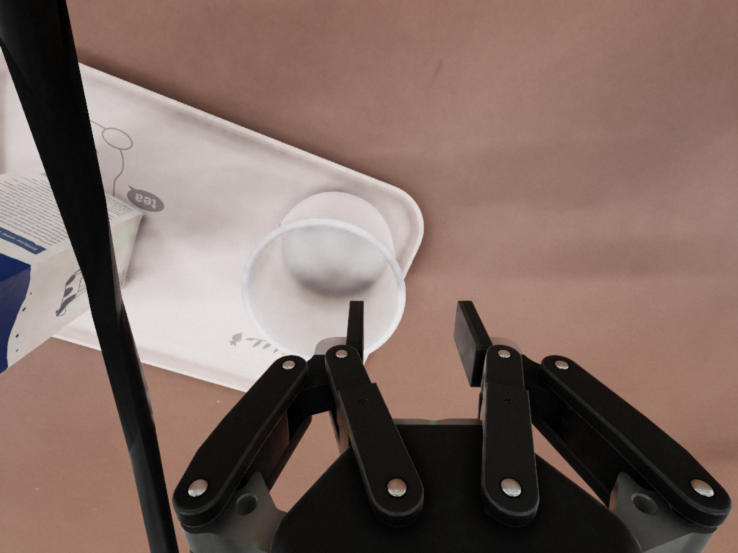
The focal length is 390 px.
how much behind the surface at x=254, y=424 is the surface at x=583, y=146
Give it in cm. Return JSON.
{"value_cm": 16.5}

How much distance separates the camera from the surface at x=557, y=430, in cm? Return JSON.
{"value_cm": 13.4}

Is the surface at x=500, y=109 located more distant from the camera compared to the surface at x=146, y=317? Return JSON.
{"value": false}

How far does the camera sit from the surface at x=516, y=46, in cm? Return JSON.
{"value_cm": 25.0}

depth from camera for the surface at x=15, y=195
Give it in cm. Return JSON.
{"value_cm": 22.9}

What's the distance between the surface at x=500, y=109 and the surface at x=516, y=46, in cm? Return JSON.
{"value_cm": 3.8}

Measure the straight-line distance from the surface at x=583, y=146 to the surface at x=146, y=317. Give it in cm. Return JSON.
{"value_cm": 37.2}

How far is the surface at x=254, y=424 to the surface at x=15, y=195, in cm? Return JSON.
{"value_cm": 23.2}

